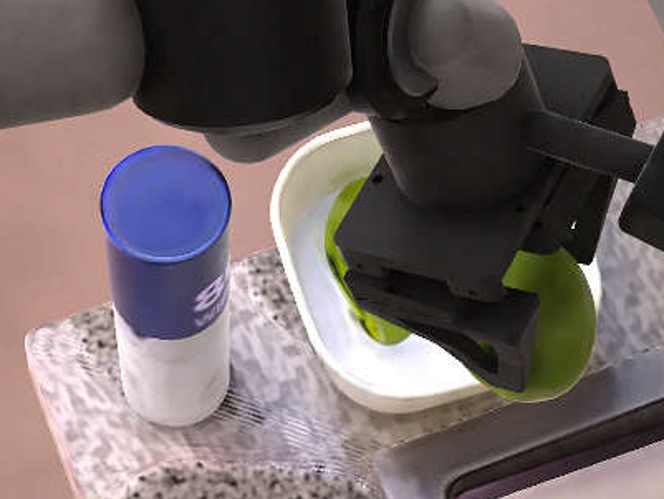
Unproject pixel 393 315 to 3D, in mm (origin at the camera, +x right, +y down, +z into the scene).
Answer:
(22, 23, 723)

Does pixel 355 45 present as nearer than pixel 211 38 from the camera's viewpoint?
No

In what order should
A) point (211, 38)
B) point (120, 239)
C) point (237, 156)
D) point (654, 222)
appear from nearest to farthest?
point (211, 38), point (237, 156), point (654, 222), point (120, 239)

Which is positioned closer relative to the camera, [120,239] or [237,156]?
[237,156]

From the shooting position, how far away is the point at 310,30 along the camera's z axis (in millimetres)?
558

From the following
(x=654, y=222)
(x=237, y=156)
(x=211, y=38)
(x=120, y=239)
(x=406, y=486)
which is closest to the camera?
(x=211, y=38)

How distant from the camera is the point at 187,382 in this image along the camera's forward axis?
85.7cm

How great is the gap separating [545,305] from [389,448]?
0.556 feet

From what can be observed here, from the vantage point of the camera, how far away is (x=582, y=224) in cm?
77.5

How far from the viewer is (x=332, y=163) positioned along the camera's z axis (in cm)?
93.2

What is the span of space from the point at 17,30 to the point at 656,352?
0.464 meters

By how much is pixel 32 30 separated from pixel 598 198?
0.278m

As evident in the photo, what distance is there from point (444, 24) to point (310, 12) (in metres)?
0.059

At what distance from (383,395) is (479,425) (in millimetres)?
67

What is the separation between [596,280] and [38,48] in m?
0.403

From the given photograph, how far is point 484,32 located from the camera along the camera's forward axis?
619mm

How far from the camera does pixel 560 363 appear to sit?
29.98 inches

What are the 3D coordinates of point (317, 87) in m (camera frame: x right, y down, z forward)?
(-0.004, -0.045, 0.566)

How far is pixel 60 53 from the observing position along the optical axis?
55.1cm

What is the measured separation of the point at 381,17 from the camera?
598 millimetres

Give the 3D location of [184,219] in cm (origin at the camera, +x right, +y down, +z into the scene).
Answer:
(-5.5, -1.1, 75.7)

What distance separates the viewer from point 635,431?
94.9 cm

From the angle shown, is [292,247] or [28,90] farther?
[292,247]
